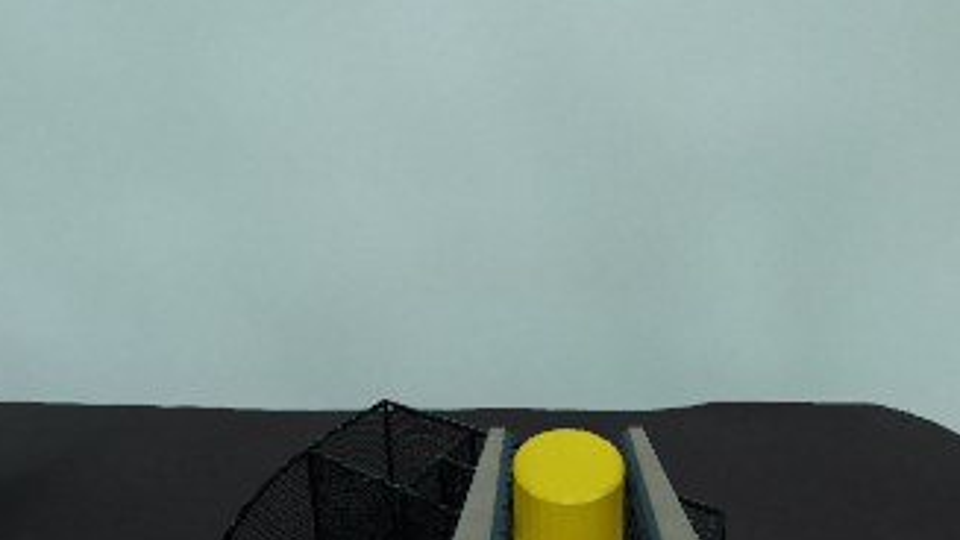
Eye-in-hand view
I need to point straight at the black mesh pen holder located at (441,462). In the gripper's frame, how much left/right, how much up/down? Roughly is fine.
To center the black mesh pen holder located at (441,462) on the tool axis, the gripper moves 6 centimetres to the left and 8 centimetres down.

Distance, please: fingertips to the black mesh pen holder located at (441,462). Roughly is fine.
The distance separating the black mesh pen holder located at (441,462) from the fingertips is 16 centimetres.

